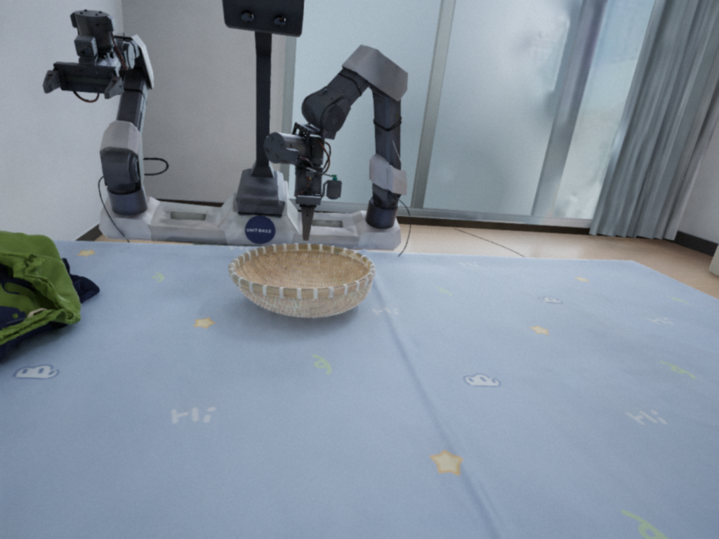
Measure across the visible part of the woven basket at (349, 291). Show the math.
Actual size ≈ 24.5 cm
Edge pixels: (229, 277), (372, 283)
Size in pixels = √((372 - 229)² + (283 - 277)²) = 143 px
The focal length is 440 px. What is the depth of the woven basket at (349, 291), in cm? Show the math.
Depth = focal length × actual size / size in pixels = 440 × 24.5 / 143 = 75.4 cm
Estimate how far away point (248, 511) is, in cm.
41.0
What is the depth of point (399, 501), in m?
0.439
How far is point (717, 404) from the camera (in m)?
0.663
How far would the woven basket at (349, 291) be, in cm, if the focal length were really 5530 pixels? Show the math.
Depth = focal length × actual size / size in pixels = 5530 × 24.5 / 143 = 947.4 cm
